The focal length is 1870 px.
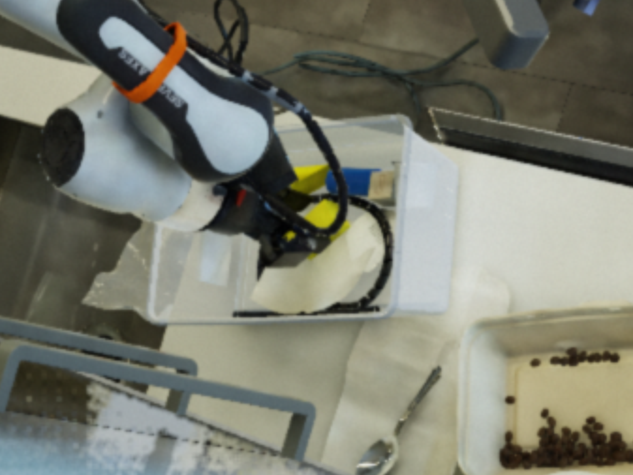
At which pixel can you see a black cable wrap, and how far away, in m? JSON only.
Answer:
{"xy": [354, 199], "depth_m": 1.930}

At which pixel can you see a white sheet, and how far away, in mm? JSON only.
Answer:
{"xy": [280, 284], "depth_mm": 1971}

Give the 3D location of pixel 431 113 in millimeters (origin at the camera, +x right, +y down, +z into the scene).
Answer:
(121, -131, 1969)

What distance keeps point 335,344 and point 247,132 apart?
1.213 feet

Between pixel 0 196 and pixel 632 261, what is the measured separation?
1.135m

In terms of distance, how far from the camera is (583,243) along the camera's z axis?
175.6 centimetres

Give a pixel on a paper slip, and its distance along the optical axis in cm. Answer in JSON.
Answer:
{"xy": [367, 235], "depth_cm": 191.9}

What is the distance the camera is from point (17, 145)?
2586mm

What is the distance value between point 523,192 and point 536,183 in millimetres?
17

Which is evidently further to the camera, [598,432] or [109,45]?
[598,432]

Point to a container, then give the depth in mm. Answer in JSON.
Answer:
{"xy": [630, 406], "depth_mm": 1684}

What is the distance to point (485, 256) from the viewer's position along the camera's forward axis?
1827 mm

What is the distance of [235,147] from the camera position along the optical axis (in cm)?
163.1

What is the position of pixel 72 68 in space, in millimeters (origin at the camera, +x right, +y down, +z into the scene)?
(-297, -206, 2290)

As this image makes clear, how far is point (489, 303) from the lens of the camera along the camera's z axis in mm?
1811

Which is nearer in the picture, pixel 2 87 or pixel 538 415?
pixel 538 415

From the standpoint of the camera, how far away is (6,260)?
8.378 ft

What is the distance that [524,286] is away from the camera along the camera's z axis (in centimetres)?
178.9

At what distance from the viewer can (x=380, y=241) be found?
1.907m

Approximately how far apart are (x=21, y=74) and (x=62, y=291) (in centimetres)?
30.3

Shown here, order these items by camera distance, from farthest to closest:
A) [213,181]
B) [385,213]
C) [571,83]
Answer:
[571,83] > [385,213] > [213,181]
